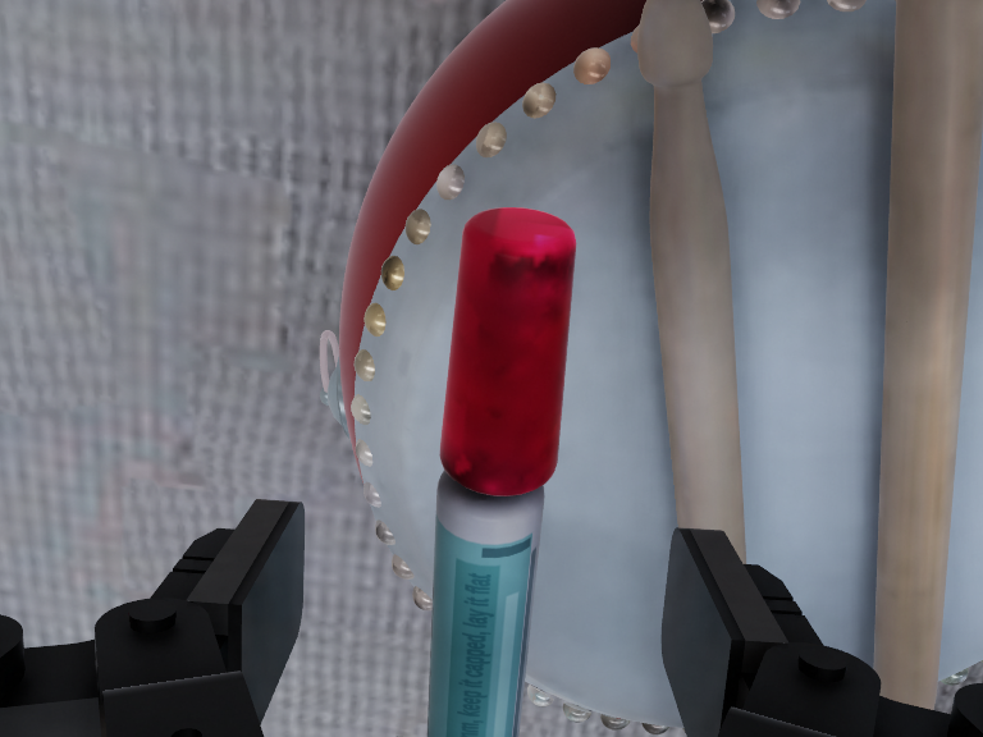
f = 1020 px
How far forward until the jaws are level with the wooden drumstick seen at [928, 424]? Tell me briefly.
2.8 inches more.
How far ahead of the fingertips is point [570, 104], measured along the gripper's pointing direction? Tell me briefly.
Estimated 3.0 inches.
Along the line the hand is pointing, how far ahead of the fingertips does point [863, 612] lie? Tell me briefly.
Roughly 4.3 inches ahead of the tips.
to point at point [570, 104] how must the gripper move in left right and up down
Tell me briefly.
Shift it 0.6 inches right and 2.8 inches up.
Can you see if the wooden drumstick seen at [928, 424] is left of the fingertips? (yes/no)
no
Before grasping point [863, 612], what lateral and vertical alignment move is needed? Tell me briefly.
Shift it 3.9 inches right and 2.3 inches down.
